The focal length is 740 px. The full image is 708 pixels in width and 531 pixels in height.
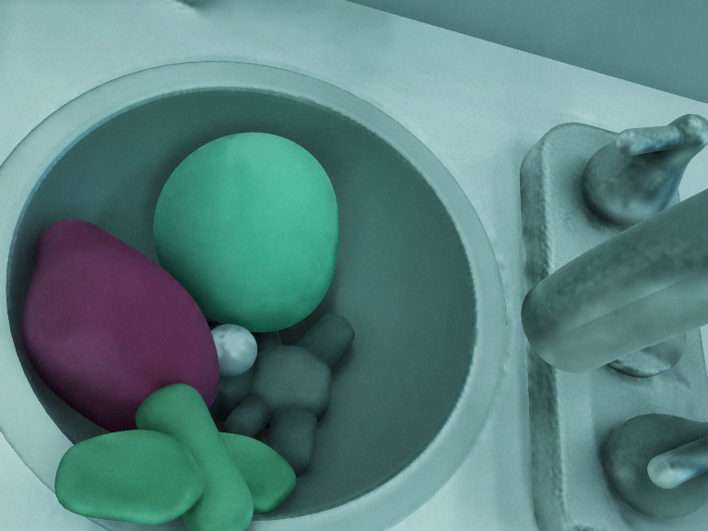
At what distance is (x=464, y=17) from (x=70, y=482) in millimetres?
225

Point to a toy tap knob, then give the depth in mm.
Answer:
(625, 175), 240 mm

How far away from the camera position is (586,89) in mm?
304

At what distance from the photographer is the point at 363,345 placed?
0.279 meters

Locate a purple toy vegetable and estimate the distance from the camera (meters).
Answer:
(134, 366), 0.192 meters

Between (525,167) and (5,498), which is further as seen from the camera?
(525,167)

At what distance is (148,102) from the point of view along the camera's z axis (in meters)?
0.240

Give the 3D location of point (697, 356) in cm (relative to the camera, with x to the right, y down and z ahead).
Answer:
(11.3, 3.0, 24.3)

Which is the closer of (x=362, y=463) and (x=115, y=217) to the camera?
(x=362, y=463)

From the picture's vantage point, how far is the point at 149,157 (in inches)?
10.18

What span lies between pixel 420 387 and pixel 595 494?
0.066 m

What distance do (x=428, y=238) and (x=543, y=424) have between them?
78 millimetres

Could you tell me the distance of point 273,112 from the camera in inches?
10.34

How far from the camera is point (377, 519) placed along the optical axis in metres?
0.205

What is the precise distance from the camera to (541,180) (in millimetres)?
256

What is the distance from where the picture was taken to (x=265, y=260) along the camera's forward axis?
22.7 cm

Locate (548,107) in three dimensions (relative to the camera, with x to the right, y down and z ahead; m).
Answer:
(0.078, -0.063, 0.293)

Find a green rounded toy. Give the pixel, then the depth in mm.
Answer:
[258,232], 226 mm

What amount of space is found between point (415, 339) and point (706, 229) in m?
0.166
